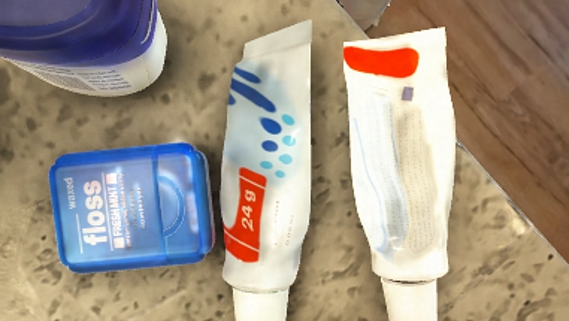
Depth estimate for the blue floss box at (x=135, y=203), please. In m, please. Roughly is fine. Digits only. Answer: 0.12
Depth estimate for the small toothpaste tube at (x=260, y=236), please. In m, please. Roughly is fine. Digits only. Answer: 0.12
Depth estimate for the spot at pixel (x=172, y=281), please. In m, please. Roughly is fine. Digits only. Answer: 0.13
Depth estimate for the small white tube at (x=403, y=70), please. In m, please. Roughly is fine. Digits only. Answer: 0.14
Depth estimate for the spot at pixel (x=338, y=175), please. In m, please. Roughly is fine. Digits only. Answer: 0.14
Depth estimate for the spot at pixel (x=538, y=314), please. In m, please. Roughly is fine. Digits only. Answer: 0.14
